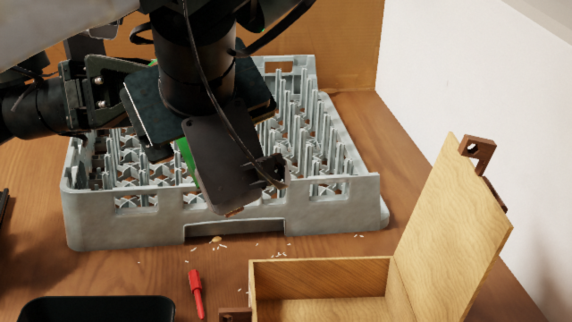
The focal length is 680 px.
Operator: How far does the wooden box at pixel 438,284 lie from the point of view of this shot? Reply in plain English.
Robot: The wooden box at pixel 438,284 is at a depth of 75.5 centimetres.
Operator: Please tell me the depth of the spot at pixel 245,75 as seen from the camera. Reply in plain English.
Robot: Relative to the camera, the spot at pixel 245,75 sits at a depth of 54.9 centimetres.
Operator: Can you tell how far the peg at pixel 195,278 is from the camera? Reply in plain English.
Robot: The peg at pixel 195,278 is at a depth of 92.4 centimetres.
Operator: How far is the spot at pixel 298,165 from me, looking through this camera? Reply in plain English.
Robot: The spot at pixel 298,165 sits 116.9 centimetres from the camera.
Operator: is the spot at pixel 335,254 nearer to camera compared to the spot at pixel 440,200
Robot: no
